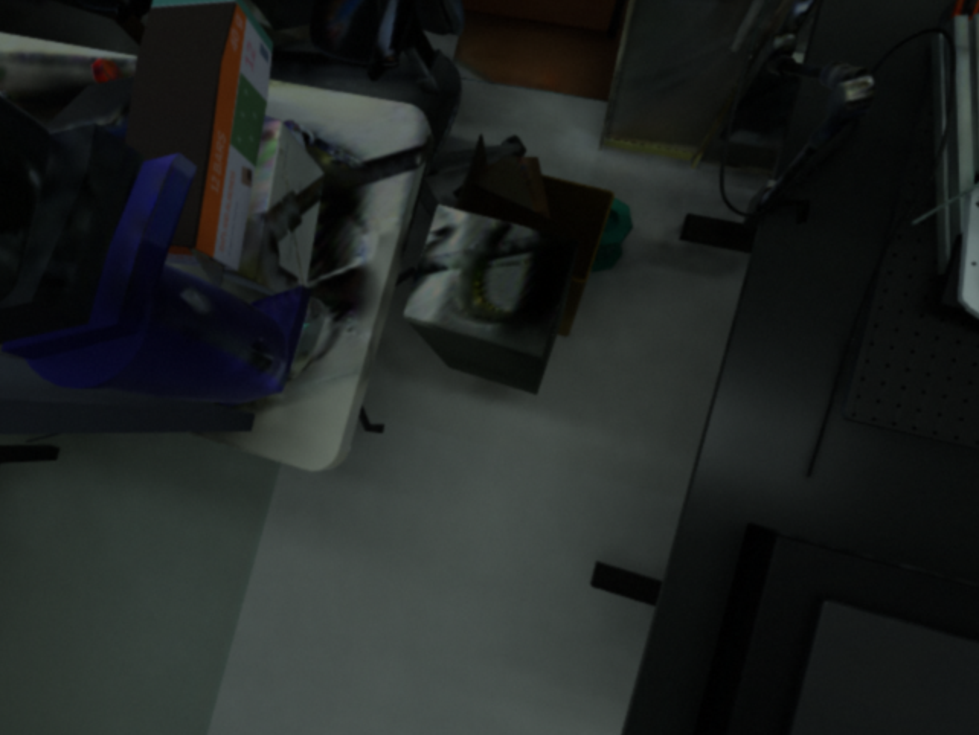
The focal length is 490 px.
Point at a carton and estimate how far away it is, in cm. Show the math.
Location: (284, 205)
Endpoints: (261, 292), (300, 143)
Size in the image = √((300 - 261)² + (292 - 143)²) = 154 px
Physical size ≈ 22.5 cm
Distance from the camera = focal length × physical size / size in the image = 490 × 22.5 / 154 = 71.6 cm
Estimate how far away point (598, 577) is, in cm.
134.8
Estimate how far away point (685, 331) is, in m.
1.405
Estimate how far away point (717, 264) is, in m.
1.401
